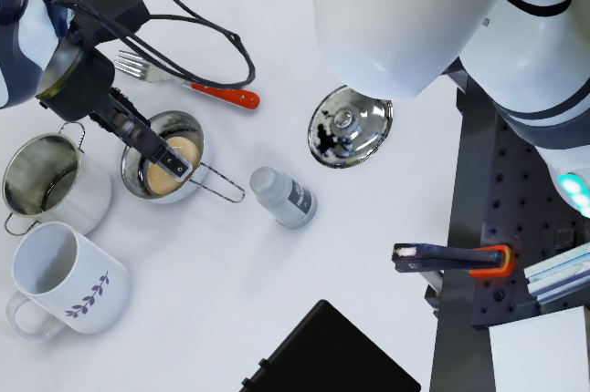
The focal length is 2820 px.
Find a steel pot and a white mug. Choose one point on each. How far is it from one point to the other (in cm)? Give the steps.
Steel pot: pixel (30, 176), depth ≈ 292.6 cm
White mug: pixel (52, 251), depth ≈ 283.6 cm
Difference across the image ≈ 8.2 cm
Depth difference = 292.6 - 283.6 = 9.0 cm
Distance = √(difference across the image² + depth difference²) = √(8.2² + 9.0²) = 12.2 cm
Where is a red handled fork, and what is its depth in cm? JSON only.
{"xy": [243, 99], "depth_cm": 283.7}
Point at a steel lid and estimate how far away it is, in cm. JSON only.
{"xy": [351, 128], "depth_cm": 275.1}
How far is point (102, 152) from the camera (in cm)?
293.1
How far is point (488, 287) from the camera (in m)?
2.44
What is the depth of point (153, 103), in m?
2.92
